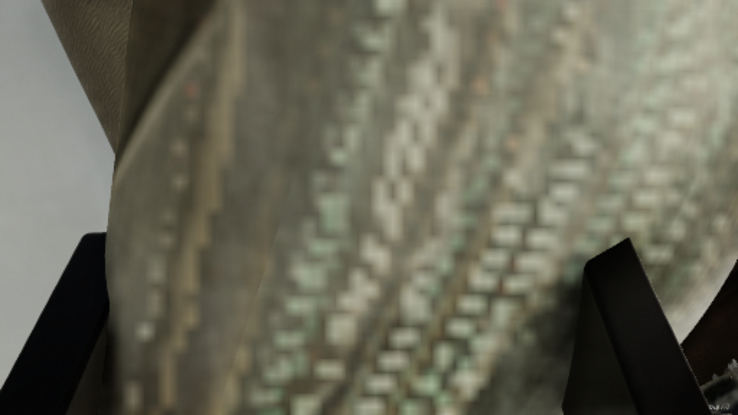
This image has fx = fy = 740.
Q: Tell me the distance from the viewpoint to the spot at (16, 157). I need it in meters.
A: It's roughly 0.76 m from the lens.
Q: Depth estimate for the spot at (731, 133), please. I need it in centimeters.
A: About 10 cm.
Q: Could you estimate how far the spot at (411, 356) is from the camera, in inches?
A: Somewhere near 3 in.
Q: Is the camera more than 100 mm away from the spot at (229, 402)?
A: nope
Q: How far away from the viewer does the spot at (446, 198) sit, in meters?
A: The spot at (446, 198) sits about 0.07 m away.
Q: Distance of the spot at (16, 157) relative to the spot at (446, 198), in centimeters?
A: 79 cm or so.
